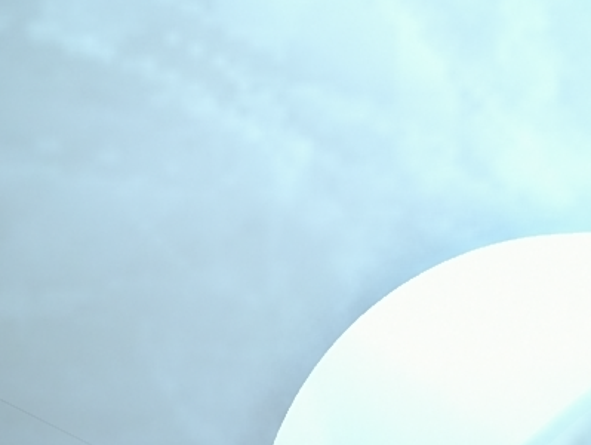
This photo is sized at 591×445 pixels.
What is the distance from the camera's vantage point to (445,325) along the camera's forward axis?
0.10 metres

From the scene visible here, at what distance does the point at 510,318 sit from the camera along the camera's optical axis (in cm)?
8.9

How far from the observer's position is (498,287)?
107 mm

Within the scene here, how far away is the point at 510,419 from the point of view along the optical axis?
0.07 metres

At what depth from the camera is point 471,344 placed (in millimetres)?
89

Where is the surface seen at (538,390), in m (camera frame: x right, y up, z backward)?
(0.013, -0.009, -0.066)

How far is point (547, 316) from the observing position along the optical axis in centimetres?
8.2

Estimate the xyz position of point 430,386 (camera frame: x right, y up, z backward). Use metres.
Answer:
(0.010, -0.012, -0.087)

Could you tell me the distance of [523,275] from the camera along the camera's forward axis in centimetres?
10.6

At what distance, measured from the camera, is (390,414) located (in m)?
0.09

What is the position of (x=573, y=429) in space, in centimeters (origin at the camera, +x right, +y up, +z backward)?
(1.3, -1.0, -5.9)

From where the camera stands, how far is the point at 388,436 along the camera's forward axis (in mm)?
85
